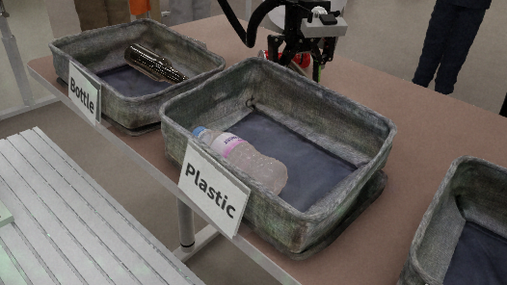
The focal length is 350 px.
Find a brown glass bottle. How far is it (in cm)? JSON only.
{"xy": [148, 58], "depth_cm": 72.8}
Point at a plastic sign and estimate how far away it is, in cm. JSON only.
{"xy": [229, 192], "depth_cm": 42.4}
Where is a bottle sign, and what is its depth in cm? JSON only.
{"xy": [87, 102], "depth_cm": 60.8}
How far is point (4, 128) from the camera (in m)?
1.921
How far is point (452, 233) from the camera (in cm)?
46.0
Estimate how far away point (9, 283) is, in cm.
50.9
